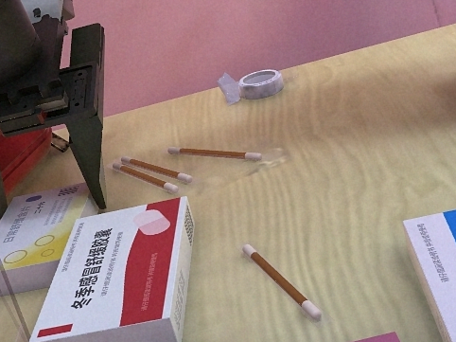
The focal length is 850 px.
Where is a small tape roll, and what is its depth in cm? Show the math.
Location: (259, 80)
Opposite edges: (221, 90), (298, 73)
Apparent span = sqrt((298 - 221)^2 + (90 - 73)^2) = 79 px
Actual span: about 6.8 cm
Depth = focal length * actual span / apparent span = 850 * 6.8 / 79 = 73.2 cm
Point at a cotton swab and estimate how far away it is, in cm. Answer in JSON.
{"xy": [256, 158], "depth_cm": 57.7}
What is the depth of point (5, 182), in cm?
62.2
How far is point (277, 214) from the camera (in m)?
0.50
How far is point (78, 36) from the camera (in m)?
0.58
